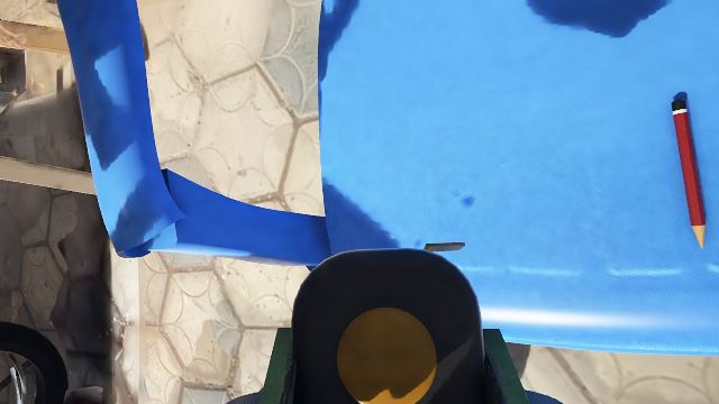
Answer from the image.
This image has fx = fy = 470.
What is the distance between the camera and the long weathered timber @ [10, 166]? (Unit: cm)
The long weathered timber @ [10, 166] sits about 111.2 cm away.

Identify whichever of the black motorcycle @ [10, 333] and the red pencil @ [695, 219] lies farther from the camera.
The black motorcycle is farther.

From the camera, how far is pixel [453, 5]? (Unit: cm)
It's about 36.4 cm away.

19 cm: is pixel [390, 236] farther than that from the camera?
Yes

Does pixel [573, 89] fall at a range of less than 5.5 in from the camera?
No

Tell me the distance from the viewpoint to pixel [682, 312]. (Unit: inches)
Approximately 11.7 in.

